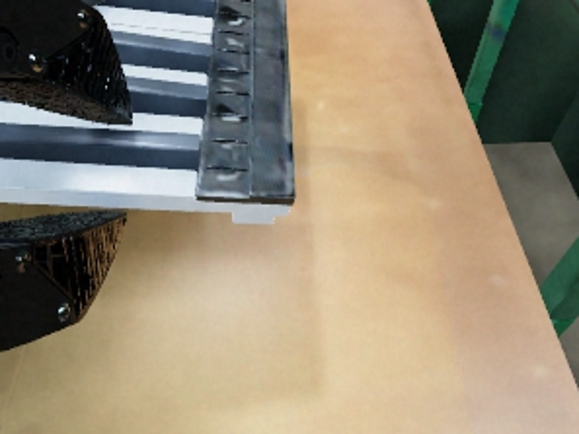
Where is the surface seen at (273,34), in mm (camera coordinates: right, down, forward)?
(-8, -88, 250)

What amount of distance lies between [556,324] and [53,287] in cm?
38.0

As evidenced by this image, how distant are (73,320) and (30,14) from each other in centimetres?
8.1

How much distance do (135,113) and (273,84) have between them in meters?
0.06

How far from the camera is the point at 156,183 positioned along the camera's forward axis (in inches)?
7.65

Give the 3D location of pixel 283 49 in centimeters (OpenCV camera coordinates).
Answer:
(-0.3, -7.9, 24.4)

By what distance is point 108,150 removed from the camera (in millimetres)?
194

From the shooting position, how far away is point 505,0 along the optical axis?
1.417 feet

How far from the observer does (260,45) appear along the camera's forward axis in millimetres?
243

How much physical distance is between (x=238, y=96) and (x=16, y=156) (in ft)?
0.28

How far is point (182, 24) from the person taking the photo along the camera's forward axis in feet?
0.81

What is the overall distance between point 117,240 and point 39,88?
6.4 cm

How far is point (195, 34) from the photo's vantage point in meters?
0.24

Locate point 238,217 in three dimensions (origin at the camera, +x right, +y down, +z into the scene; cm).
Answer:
(-1.9, -0.1, 20.6)

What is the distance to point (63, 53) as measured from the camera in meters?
0.14

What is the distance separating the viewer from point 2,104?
0.20 meters

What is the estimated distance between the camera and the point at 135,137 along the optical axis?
196 millimetres
